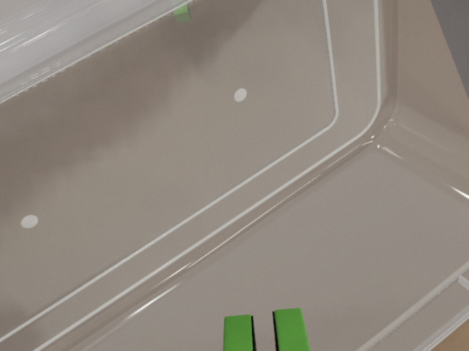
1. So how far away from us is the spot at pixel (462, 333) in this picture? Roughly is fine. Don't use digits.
twenty-four centimetres
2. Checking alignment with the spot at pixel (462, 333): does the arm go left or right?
right
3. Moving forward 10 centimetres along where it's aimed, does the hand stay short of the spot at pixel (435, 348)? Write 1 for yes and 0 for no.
0
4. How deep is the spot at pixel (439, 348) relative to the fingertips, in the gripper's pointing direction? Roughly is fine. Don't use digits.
seven centimetres
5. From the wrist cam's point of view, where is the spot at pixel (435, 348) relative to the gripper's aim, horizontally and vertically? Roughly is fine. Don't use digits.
right by eight centimetres; down by five centimetres
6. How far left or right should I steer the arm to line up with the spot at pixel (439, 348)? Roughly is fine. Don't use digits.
right by nine centimetres
